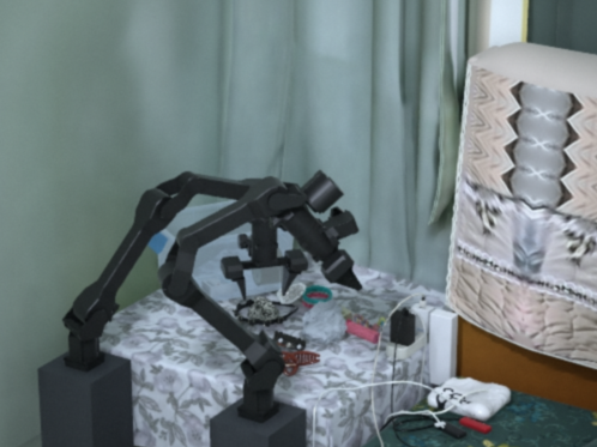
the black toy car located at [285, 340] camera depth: 4.13 m
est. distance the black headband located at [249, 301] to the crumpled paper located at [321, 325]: 0.26 m
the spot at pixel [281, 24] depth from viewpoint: 4.43 m
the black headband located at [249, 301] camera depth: 4.36 m
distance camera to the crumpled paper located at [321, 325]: 4.17 m
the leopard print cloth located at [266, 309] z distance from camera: 4.27 m
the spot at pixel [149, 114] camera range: 4.45 m
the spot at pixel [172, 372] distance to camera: 4.08 m
